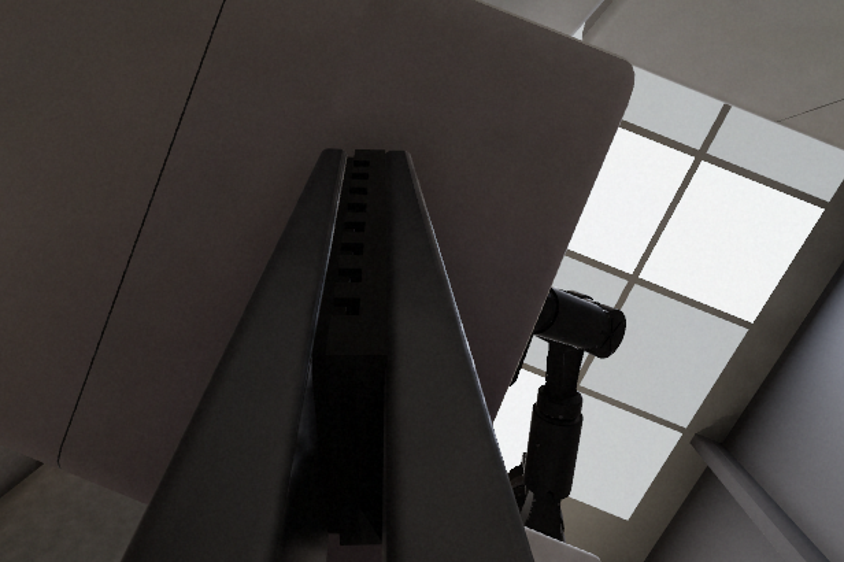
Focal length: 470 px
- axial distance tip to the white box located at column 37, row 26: 38 mm
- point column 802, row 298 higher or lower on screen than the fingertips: lower
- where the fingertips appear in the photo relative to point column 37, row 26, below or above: below
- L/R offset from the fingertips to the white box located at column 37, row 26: 61 mm left
